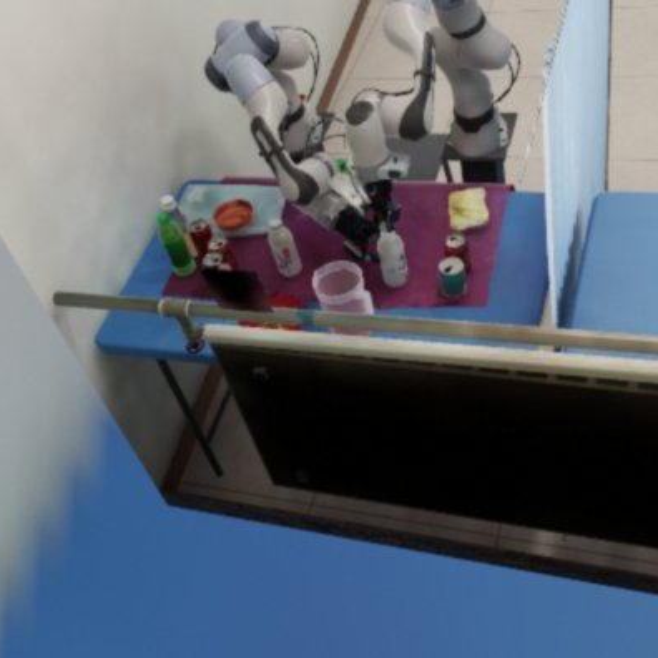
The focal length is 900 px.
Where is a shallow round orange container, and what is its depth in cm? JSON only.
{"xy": [228, 213], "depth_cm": 274.5}
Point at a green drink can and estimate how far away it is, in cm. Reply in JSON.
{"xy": [454, 284], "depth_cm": 231.4}
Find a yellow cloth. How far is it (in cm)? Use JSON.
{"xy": [469, 206], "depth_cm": 252.2}
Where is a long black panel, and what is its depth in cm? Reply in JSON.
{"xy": [349, 412], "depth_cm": 229.7}
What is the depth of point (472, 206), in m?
2.521
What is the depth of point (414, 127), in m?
2.072
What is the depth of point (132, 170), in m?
2.716
